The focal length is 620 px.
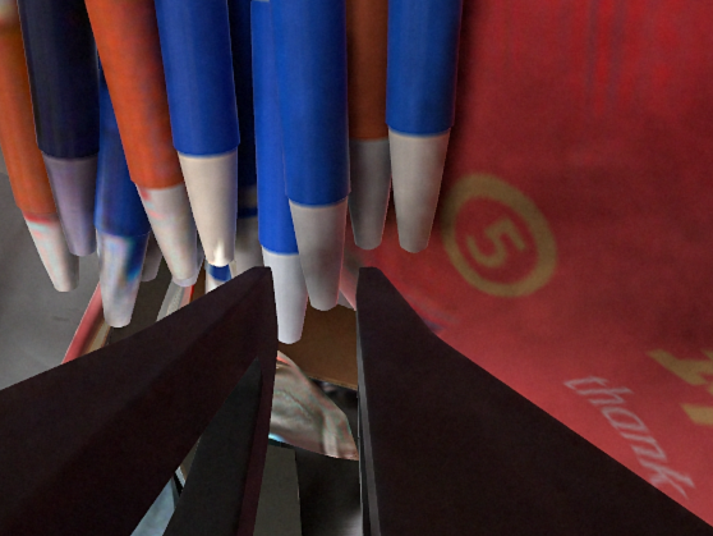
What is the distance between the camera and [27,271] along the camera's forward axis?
0.706 m

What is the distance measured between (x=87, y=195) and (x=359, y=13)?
0.185 feet

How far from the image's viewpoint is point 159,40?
3.49 inches

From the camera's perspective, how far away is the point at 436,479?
0.113 feet

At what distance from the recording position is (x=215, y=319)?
6.5 cm

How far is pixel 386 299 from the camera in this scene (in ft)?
0.238

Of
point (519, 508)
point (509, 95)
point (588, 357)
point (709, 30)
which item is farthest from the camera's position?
point (588, 357)

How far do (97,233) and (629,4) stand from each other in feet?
0.298

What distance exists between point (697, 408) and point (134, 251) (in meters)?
0.101

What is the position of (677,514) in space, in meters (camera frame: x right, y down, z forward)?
(0.016, 0.012, 0.031)

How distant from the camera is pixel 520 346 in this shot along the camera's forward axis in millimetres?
110

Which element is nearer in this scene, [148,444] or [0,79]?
[148,444]

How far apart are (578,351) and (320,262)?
4.7 cm

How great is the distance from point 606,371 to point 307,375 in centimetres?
20.0

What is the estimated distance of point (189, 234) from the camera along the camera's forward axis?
0.108 m

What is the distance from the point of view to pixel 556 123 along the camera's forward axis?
0.080 metres

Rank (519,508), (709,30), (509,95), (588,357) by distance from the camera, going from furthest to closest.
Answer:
1. (588,357)
2. (509,95)
3. (709,30)
4. (519,508)

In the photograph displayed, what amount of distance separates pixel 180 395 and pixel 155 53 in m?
0.056

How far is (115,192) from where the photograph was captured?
0.105 m

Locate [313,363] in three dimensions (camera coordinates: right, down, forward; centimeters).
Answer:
(-2.1, 4.6, 29.9)

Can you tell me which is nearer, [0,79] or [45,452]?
[45,452]

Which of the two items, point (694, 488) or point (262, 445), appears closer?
point (262, 445)

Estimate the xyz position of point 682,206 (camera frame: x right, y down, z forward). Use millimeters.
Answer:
(40, -8, 75)
